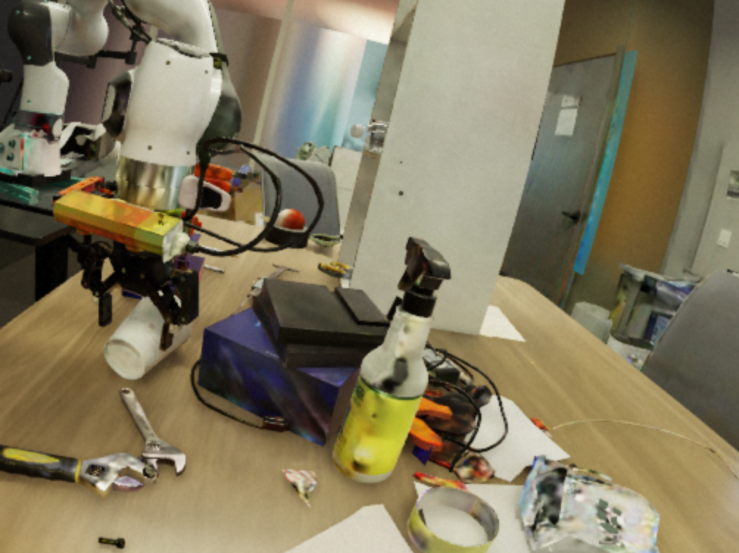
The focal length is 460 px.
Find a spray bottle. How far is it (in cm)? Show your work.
Position in the image: (386, 418)
Opposite edges: (356, 385), (417, 405)
Apparent size = √((417 - 356)² + (405 - 385)²) = 64 px
True size ≈ 6.3 cm
Distance = focal length · true size / apparent size = 460 · 6.3 / 64 = 45.3 cm
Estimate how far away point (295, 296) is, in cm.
58.2
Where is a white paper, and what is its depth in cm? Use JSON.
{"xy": [520, 441], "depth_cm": 55.9}
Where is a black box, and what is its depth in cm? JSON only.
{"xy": [299, 306], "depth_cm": 55.2}
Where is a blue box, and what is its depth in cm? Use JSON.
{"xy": [250, 353], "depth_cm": 49.9}
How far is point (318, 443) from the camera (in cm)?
48.4
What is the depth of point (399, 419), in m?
0.42
